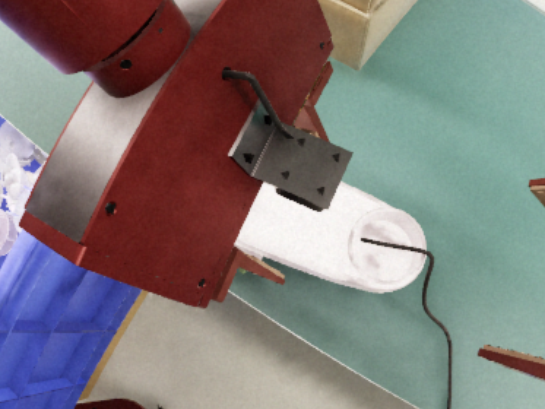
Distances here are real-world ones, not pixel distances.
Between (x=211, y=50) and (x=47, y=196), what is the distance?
0.07 metres

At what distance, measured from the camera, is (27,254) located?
1.264 feet

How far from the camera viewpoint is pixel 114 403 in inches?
30.45

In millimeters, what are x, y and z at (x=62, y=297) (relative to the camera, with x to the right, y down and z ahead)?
(-278, 111, 504)

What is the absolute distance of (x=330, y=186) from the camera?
0.17 metres

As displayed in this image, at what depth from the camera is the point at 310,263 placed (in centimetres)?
25.1

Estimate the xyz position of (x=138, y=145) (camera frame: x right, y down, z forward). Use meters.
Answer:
(-0.040, -0.018, 0.123)

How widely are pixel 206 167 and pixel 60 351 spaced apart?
590mm

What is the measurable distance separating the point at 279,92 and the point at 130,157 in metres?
0.08

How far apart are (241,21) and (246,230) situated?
0.14 metres

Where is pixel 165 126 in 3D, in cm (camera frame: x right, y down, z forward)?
(-3.4, -2.5, 13.1)

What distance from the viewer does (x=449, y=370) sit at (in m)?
0.26

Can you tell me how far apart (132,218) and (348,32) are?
0.24m

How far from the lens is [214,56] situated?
0.455ft

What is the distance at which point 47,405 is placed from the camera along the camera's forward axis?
615 mm

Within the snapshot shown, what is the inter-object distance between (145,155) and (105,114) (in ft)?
0.08

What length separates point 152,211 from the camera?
0.445 feet

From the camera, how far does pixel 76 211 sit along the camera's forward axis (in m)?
0.12
